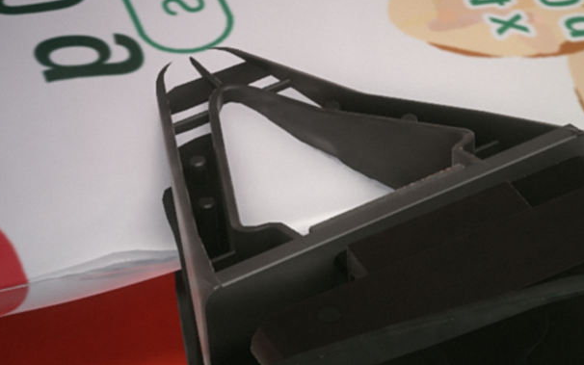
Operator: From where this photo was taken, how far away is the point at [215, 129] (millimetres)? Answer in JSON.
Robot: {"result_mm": 429}
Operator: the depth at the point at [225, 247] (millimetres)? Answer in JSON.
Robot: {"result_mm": 415}
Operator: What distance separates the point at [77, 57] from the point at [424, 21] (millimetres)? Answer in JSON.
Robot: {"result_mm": 60}
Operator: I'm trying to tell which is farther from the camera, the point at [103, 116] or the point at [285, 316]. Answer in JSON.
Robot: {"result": "point at [103, 116]"}
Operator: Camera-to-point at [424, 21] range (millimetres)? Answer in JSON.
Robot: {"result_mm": 455}
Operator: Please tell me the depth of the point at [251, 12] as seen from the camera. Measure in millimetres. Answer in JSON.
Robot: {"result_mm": 457}
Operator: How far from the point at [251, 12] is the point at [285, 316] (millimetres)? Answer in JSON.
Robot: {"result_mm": 107}
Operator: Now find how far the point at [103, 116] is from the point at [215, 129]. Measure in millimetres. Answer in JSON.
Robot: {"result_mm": 20}
